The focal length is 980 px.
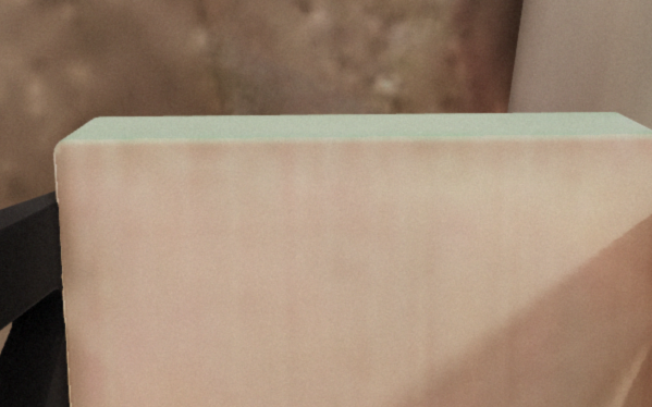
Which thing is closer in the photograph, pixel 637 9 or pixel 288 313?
pixel 288 313

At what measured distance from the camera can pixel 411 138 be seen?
0.110 metres

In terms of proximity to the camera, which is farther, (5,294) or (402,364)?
(402,364)

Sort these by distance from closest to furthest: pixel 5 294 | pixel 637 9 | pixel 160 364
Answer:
1. pixel 5 294
2. pixel 160 364
3. pixel 637 9

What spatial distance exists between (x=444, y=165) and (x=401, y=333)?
0.81 inches

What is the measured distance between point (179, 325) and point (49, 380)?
1.6 cm

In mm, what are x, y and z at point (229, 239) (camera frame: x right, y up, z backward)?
(-11, -4, -113)

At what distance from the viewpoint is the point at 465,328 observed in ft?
0.379

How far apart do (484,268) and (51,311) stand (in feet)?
0.166

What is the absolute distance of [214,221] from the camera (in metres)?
0.112

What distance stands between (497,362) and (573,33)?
14.3 cm

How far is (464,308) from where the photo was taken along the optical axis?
0.377 ft

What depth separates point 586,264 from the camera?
11.4 cm

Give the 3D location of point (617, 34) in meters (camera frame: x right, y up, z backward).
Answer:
(0.063, 0.037, -0.212)

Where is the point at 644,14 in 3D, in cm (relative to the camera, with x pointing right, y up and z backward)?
(6.5, 3.8, -19.8)

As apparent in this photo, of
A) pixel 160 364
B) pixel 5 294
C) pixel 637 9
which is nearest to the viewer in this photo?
pixel 5 294

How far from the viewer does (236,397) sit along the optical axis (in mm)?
118

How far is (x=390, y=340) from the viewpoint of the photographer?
0.116m

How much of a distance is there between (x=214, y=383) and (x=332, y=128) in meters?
0.033

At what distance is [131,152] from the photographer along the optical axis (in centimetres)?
11.0

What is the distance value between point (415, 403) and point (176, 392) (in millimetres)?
28

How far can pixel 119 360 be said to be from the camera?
116 mm
